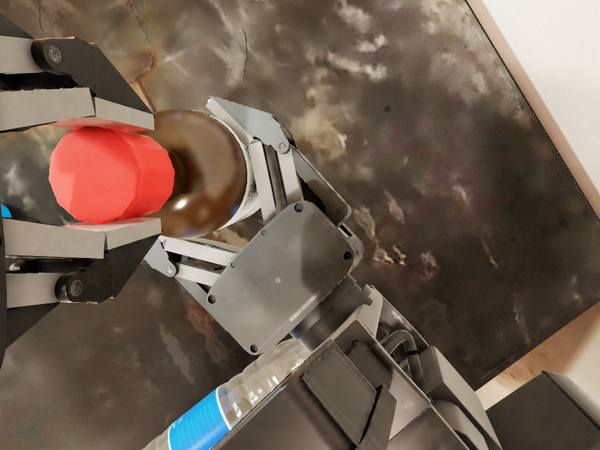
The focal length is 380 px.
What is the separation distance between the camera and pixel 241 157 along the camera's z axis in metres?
0.207

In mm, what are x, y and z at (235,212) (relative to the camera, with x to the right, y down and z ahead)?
(-36, -7, 216)

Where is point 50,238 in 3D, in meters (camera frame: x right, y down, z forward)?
(-0.064, 0.003, 0.100)

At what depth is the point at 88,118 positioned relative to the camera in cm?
12.1

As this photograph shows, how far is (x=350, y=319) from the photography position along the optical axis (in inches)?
7.05

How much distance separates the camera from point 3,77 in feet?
0.369

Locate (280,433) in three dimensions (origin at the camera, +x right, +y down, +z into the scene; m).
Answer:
(-0.005, 0.051, 0.096)

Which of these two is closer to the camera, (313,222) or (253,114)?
(313,222)

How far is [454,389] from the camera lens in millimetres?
196

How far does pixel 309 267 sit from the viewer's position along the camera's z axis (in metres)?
0.193

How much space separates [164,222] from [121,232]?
0.063 metres

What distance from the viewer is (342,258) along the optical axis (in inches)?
7.42

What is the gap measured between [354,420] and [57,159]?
0.132 m

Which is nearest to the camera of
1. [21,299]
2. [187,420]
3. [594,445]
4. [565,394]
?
[21,299]

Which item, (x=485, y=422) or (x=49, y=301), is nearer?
(x=49, y=301)

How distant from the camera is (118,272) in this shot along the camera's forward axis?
0.428 ft

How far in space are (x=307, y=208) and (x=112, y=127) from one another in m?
0.093

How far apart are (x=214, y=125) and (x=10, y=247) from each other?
126 mm

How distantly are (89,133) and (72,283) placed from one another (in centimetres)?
5.8

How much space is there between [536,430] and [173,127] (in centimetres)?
23.2

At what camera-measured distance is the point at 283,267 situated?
0.644 ft

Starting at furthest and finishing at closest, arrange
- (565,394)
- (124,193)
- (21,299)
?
(565,394) → (124,193) → (21,299)

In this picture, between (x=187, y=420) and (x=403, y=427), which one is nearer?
(x=403, y=427)
